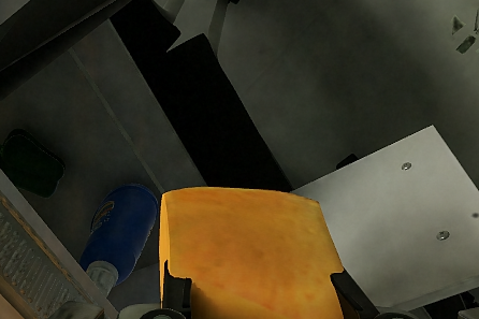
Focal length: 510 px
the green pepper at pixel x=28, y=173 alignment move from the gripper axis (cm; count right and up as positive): (-14.8, -3.1)
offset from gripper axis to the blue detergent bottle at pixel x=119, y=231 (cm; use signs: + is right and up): (-6.9, -6.9)
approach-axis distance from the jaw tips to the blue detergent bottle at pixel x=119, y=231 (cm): 24.1
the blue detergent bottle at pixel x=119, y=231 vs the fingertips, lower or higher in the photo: higher
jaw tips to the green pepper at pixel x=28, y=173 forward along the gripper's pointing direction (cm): 28.4
